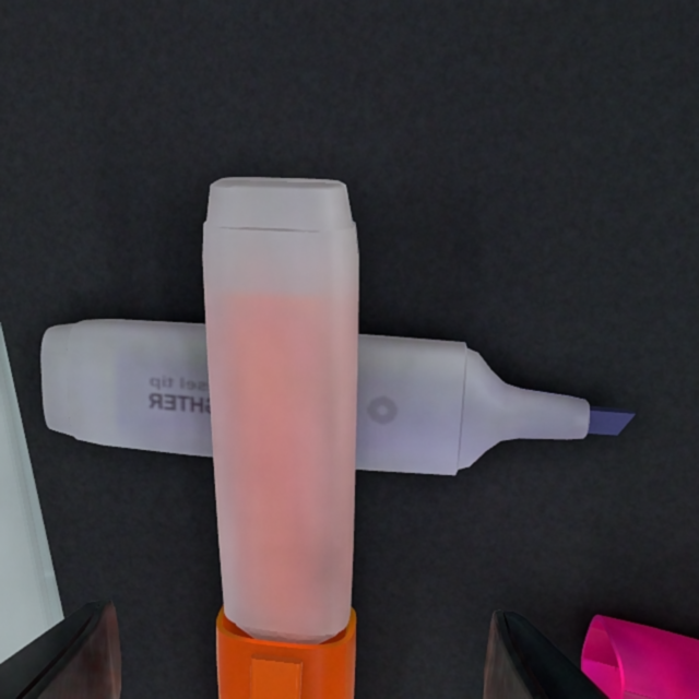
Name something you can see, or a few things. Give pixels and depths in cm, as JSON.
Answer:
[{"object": "purple highlighter", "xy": [414, 423], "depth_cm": 13.1}, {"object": "orange highlighter", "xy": [274, 304], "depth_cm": 11.3}]

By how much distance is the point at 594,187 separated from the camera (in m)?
0.133

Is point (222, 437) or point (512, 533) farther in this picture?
point (512, 533)

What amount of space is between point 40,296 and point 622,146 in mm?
115

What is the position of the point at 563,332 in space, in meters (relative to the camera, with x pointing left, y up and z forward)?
(-0.039, 0.003, 0.138)

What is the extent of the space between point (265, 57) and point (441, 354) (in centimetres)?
6.4

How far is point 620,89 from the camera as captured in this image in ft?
0.426

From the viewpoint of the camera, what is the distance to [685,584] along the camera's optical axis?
142mm

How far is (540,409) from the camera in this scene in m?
0.130

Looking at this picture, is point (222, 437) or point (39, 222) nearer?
point (222, 437)

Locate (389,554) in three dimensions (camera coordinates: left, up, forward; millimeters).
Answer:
(-8, -41, 150)

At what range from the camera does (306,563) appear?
128mm

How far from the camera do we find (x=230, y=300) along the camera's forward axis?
0.373 ft

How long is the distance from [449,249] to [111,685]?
3.53 inches

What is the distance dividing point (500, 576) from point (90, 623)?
0.279 feet

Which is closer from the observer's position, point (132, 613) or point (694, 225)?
point (694, 225)

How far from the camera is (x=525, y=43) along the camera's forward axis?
0.429 feet

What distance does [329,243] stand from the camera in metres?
0.109
